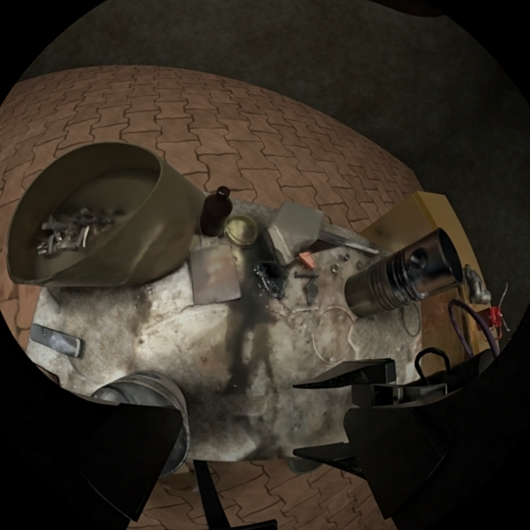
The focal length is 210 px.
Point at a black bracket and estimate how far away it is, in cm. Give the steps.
Pixel: (275, 280)
Opposite edges: (258, 276), (286, 284)
Span in pixels = √((286 − 258)² + (284 − 276)²) = 29 px
Actual span ≈ 5.2 cm
Depth = focal length × actual span ÷ span in pixels = 210 × 5.2 ÷ 29 = 37.7 cm
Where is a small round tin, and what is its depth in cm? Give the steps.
Pixel: (237, 234)
Opposite edges: (233, 246), (248, 216)
Span in pixels = √((248 − 233)² + (246 − 216)²) = 34 px
Actual span ≈ 6.4 cm
Depth = focal length × actual span ÷ span in pixels = 210 × 6.4 ÷ 34 = 39.5 cm
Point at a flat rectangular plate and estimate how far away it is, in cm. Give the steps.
Pixel: (209, 279)
Opposite edges: (209, 246), (217, 302)
Span in pixels = √((217 − 209)² + (302 − 246)²) = 57 px
Actual span ≈ 9.6 cm
Depth = focal length × actual span ÷ span in pixels = 210 × 9.6 ÷ 57 = 35.4 cm
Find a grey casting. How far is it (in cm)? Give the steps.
Pixel: (299, 232)
Opposite edges: (270, 223), (312, 244)
Span in pixels = √((312 − 270)² + (244 − 223)²) = 47 px
Actual span ≈ 9.5 cm
Depth = focal length × actual span ÷ span in pixels = 210 × 9.5 ÷ 47 = 42.4 cm
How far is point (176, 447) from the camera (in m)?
0.14
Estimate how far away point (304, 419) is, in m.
0.31
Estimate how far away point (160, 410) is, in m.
0.07
